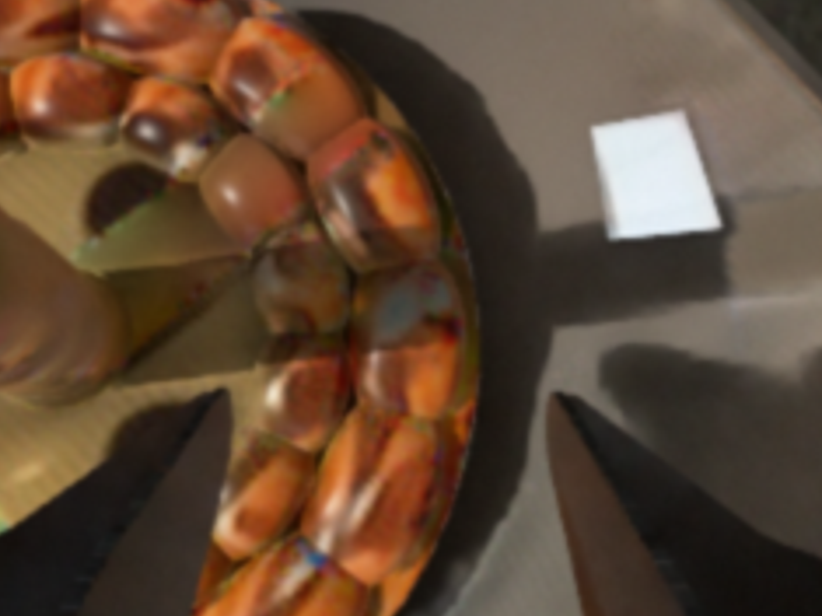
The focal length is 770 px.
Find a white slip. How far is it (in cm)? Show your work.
Location: (666, 194)
Opposite edges: (598, 185), (702, 169)
Size in pixels = sqrt((702 - 598)^2 + (185 - 169)^2) = 105 px
Real size: about 2.1 cm
Distance = focal length * real size / size in pixels = 770 * 2.1 / 105 = 15.4 cm
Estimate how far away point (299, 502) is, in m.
0.112
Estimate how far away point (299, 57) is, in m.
0.124
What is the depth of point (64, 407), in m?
0.112
